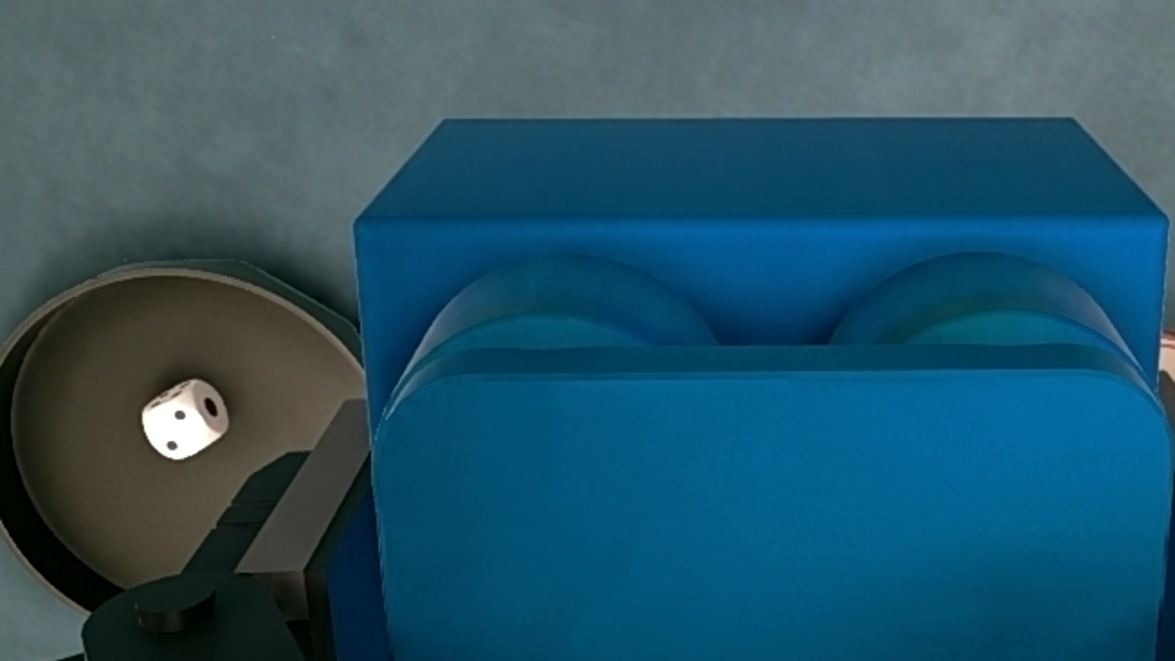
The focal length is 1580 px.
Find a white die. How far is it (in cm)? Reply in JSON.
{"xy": [173, 436], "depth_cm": 30.7}
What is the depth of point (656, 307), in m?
0.116
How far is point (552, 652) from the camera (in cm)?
10.8
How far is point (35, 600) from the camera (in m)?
0.338
